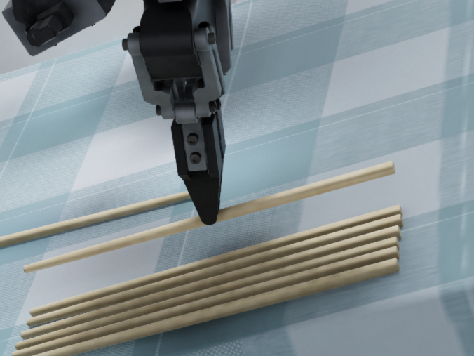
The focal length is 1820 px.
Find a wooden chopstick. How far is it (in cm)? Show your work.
Location: (338, 184)
Edge pixels: (217, 216), (394, 166)
Size in pixels = sqrt((394 - 217)**2 + (216 - 166)**2) = 184 px
Physical size ~ 9.2 cm
Distance = focal length * physical size / size in pixels = 1820 * 9.2 / 184 = 91.0 cm
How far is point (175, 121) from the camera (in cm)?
87.3
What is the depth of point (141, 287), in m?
0.91
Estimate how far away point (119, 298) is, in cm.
91.0
